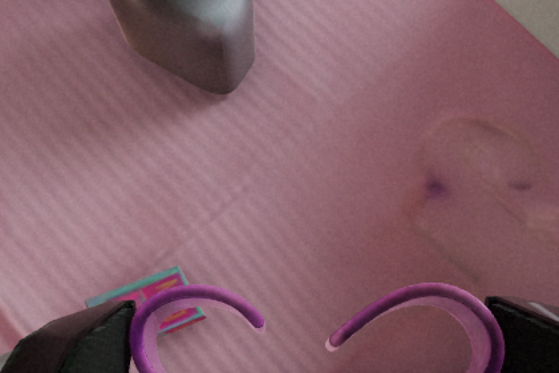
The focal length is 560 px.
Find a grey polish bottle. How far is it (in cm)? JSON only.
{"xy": [197, 15], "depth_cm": 13.1}
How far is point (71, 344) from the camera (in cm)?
7.5
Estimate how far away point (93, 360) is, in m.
0.08
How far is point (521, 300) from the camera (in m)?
0.10
